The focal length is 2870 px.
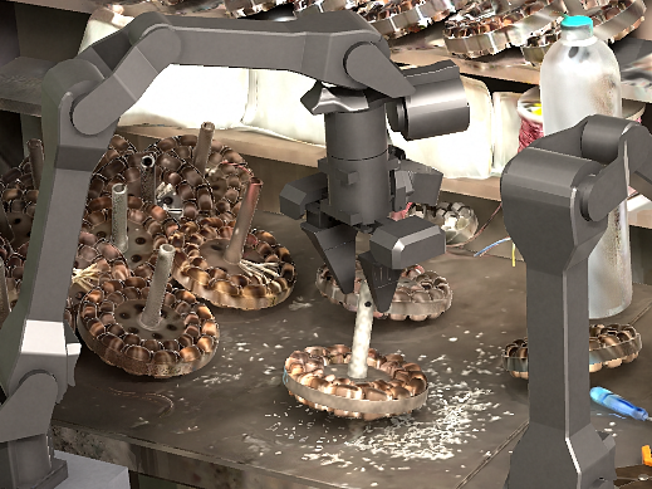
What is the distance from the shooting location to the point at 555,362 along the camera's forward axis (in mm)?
2285

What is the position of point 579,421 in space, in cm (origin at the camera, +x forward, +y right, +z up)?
(231.4, 20.5, -14.3)

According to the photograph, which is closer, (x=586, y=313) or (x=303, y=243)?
(x=586, y=313)

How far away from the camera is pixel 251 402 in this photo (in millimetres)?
2770

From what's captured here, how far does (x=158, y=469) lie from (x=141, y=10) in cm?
66.4

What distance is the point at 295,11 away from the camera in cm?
304.7

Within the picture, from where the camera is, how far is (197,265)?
293.9cm

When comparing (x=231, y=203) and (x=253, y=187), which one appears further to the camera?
(x=231, y=203)

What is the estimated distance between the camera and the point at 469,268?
301.1cm

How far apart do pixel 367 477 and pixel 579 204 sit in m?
0.498

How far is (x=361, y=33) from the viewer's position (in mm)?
2554

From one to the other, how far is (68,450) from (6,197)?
1.392 ft

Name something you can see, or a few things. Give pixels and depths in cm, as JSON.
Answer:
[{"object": "copper wound stator", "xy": [390, 385], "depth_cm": 268.3}]

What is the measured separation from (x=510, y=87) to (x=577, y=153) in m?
0.807

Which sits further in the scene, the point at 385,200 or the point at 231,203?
the point at 231,203

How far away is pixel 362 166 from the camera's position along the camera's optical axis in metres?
2.608

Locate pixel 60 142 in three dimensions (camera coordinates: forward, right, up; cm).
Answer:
(250.0, -23.1, 8.9)

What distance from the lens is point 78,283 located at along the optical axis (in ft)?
9.647
